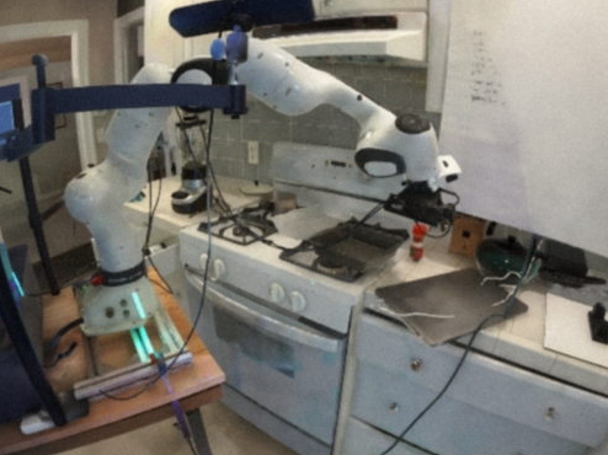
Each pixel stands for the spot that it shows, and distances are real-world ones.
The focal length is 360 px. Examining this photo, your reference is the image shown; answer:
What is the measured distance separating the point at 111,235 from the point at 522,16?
115.7 cm

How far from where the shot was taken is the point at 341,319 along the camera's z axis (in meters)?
0.944

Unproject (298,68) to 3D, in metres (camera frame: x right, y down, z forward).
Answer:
(-0.011, -0.300, 0.641)

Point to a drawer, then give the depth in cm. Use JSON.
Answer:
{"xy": [558, 402], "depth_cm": 63.4}

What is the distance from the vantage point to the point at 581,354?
2.099ft

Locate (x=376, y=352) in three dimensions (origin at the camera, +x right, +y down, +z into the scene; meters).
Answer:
(0.195, 0.335, 0.927)

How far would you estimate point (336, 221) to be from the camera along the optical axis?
1452mm

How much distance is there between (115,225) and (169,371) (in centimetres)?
34.0

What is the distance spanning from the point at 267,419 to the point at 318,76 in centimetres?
127.2

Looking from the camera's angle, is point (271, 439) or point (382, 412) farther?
point (271, 439)

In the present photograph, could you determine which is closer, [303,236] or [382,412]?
[382,412]

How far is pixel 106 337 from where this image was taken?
811 millimetres

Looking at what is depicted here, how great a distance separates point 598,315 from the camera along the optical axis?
73.6 cm

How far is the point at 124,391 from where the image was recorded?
2.134ft

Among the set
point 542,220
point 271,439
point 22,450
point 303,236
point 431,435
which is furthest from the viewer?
point 271,439

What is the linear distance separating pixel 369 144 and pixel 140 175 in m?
0.507

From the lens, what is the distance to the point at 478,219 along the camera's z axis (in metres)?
1.051

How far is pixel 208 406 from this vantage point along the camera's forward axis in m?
1.601
